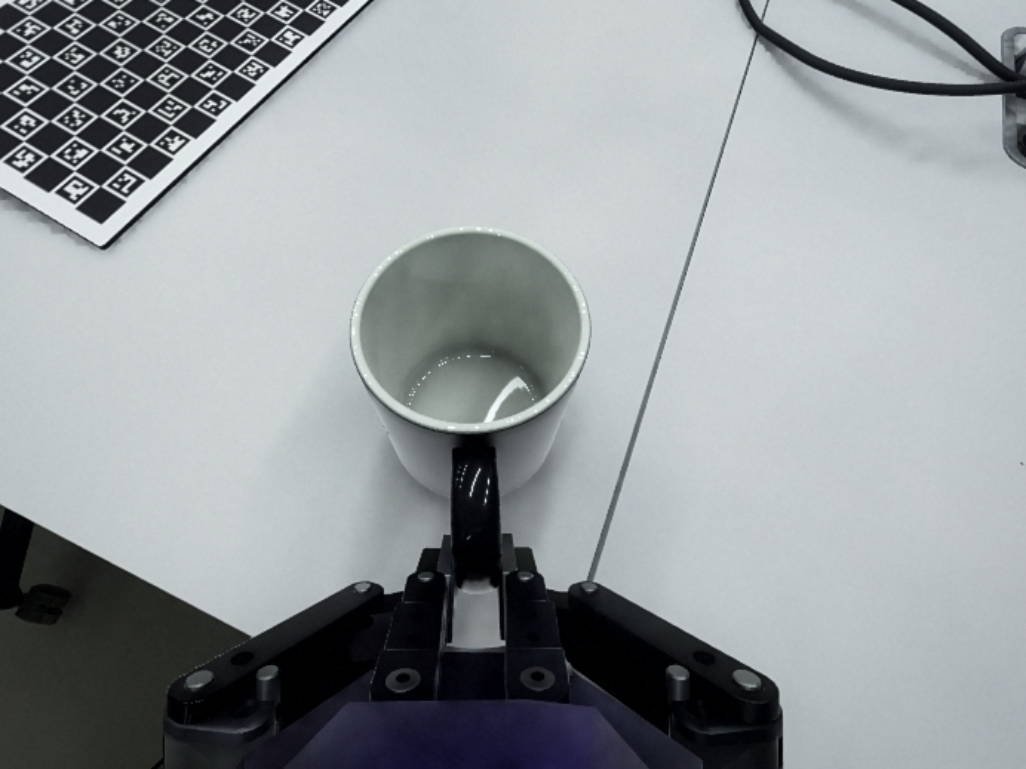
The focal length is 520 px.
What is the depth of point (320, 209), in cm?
31.9
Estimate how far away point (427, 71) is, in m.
0.374
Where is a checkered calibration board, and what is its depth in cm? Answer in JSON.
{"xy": [86, 94], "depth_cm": 34.0}
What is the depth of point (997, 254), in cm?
30.9
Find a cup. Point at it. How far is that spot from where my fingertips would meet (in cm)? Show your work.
Where the fingertips would meet: at (478, 559), depth ≈ 19.9 cm
Cup: at (438, 316), depth ≈ 23.8 cm
Ahead = object depth - fingertip depth = 23.8 - 19.9 = 3.9 cm
Right of the fingertips ≈ -1.9 cm
Down from the fingertips ≈ -9.6 cm
Distance = √(ahead² + right² + down²) = √(3.9² + (-1.9)² + (-9.6)²) = 10.5 cm
